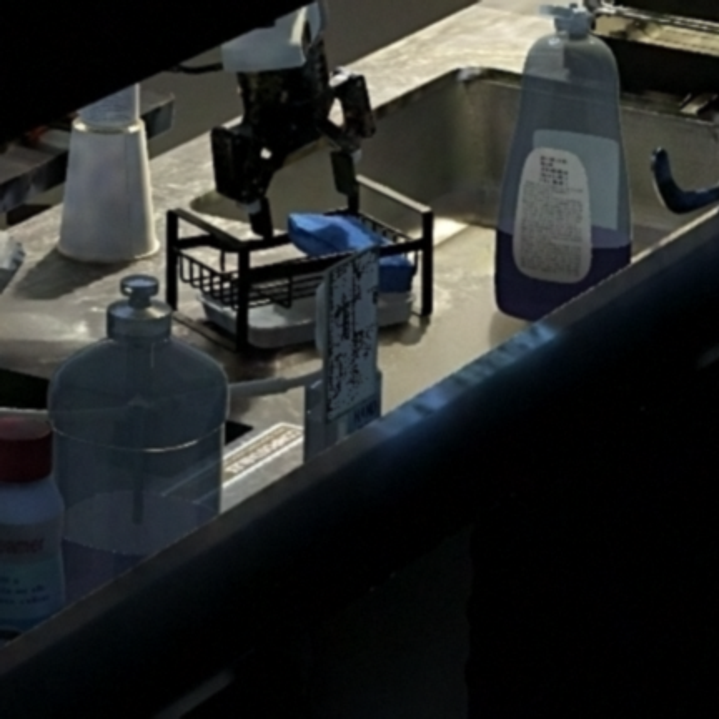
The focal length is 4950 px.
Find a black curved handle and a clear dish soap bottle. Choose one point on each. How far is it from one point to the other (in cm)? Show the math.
Black curved handle: pixel (669, 188), depth ≈ 413.0 cm
Clear dish soap bottle: pixel (561, 99), depth ≈ 395.1 cm
Offset across the image ≈ 10.9 cm
Depth offset = 413.0 - 395.1 = 17.9 cm
Straight-line distance = √(offset across the image² + depth offset²) = √(10.9² + 17.9²) = 21.0 cm
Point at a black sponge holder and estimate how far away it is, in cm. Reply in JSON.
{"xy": [310, 262], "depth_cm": 394.3}
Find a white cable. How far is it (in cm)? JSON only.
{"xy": [280, 385], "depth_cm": 351.8}
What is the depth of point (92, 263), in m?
4.119
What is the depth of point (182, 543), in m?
3.307
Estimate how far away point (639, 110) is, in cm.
463.3
